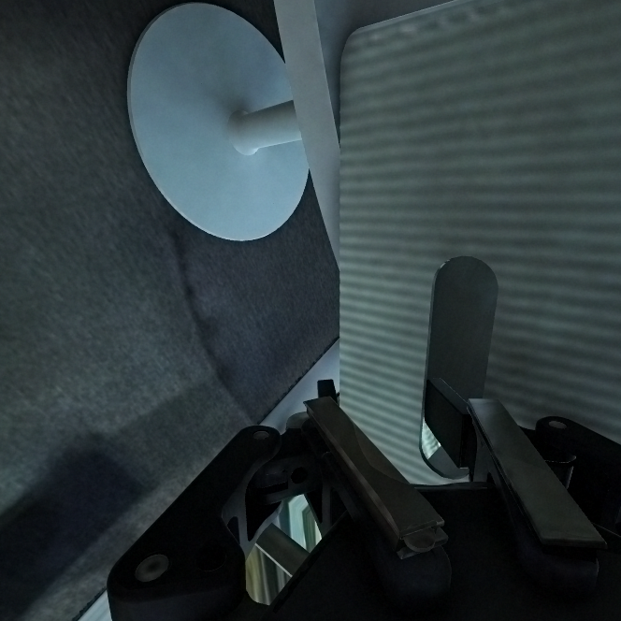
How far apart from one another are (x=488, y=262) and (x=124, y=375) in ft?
2.877

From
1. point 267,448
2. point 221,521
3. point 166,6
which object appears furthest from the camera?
point 166,6

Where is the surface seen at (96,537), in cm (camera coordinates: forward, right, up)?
(84.5, -49.8, -53.3)

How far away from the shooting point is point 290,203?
109.7 cm

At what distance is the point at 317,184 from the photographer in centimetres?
18.0

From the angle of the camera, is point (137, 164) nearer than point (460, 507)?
No

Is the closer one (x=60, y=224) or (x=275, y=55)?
(x=60, y=224)

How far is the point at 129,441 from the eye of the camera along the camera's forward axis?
868 millimetres

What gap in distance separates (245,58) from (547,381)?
104.8 centimetres

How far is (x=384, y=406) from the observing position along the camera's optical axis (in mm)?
171

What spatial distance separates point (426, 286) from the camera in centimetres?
14.5

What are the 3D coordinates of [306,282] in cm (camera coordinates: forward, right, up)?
(121.8, -1.0, 9.1)

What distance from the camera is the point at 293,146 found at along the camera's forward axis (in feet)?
3.502

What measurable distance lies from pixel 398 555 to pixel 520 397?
9.4cm

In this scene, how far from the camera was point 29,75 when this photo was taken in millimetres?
656

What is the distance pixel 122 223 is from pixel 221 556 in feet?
2.775

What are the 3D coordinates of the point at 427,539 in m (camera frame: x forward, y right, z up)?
(0.058, 0.020, -0.039)

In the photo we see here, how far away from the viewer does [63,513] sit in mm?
787

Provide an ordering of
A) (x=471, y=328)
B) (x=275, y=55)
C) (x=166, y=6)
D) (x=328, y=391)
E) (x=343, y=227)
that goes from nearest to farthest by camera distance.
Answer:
(x=328, y=391)
(x=343, y=227)
(x=471, y=328)
(x=166, y=6)
(x=275, y=55)

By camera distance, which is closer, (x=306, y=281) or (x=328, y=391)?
(x=328, y=391)

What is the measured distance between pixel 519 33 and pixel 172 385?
37.60 inches

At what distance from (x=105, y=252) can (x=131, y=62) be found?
0.379 meters

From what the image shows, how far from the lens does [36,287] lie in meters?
0.702
